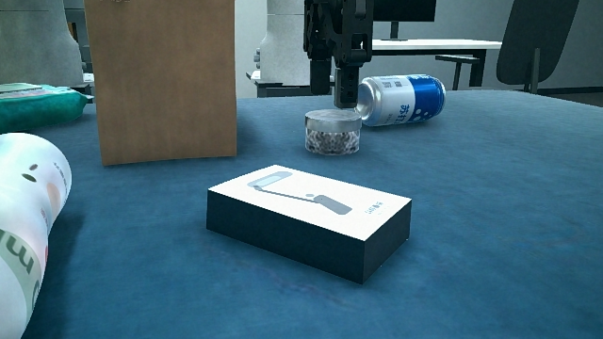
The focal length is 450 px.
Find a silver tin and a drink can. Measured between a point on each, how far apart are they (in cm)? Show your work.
Silver tin: pixel (317, 144), depth ≈ 46.6 cm
Drink can: pixel (376, 104), depth ≈ 55.9 cm
Gap in the image plane ≈ 9.5 cm
Depth gap = 55.9 - 46.6 = 9.3 cm
Distance = √(gap in the image plane² + depth gap²) = √(9.5² + 9.3²) = 13.3 cm
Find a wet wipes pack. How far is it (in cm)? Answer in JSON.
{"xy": [37, 109], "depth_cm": 55.5}
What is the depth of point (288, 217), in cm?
25.5
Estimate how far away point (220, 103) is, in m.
0.435
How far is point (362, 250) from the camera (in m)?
0.232
